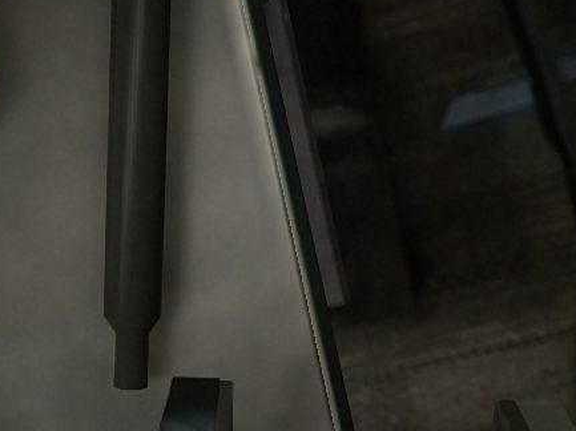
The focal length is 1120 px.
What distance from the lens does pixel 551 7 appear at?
100.1 cm

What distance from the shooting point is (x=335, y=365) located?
0.705 ft

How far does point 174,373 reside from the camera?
0.21 metres

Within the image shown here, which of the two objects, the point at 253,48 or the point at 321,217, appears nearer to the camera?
the point at 253,48

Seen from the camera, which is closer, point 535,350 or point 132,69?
point 132,69

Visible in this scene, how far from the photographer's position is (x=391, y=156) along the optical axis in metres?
1.04

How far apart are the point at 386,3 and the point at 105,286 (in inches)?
34.02

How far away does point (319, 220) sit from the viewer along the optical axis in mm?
1009

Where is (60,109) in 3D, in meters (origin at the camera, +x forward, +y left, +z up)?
(0.206, 0.042, 0.019)

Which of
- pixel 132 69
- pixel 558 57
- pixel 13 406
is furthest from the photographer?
pixel 558 57

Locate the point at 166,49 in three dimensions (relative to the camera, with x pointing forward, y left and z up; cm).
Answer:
(19.4, 2.1, 2.9)

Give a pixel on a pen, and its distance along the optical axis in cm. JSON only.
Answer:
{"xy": [145, 12], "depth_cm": 19.0}

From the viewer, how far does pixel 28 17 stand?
206 millimetres

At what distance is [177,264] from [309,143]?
2.639ft

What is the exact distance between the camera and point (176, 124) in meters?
0.20

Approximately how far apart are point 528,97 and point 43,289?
2.799ft

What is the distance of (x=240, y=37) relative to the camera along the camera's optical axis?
0.20 m
